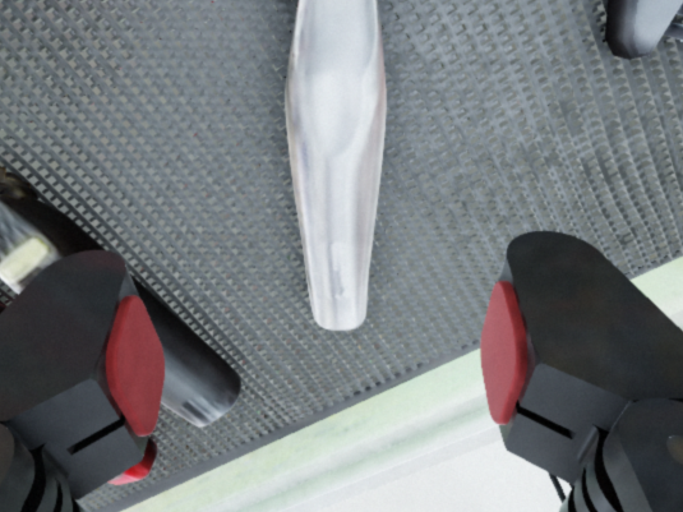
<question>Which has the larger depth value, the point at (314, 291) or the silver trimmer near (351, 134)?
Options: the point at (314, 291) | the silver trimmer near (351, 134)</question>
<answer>the point at (314, 291)</answer>
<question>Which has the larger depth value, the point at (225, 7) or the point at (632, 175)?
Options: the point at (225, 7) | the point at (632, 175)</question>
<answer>the point at (632, 175)</answer>
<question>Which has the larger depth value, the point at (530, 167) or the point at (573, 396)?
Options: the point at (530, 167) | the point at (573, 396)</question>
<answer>the point at (530, 167)</answer>
